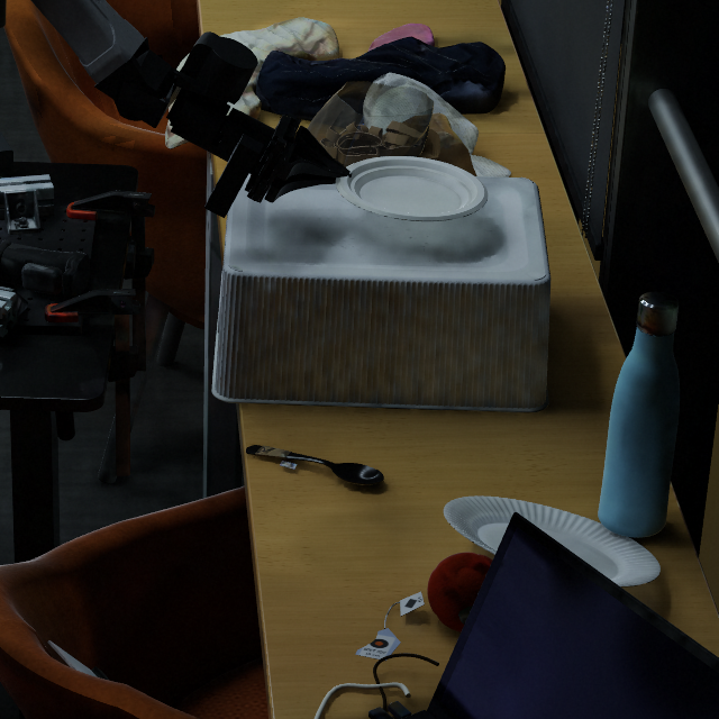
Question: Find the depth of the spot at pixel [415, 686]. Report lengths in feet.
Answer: 8.3 feet

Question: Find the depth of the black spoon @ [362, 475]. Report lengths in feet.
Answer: 9.3 feet

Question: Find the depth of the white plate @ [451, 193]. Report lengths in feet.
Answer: 9.9 feet

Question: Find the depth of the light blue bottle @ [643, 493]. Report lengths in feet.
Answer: 9.0 feet

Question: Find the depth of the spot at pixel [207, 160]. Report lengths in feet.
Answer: 11.9 feet

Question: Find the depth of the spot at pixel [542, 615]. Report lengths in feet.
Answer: 7.8 feet

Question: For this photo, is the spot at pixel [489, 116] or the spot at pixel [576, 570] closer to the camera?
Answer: the spot at pixel [576, 570]

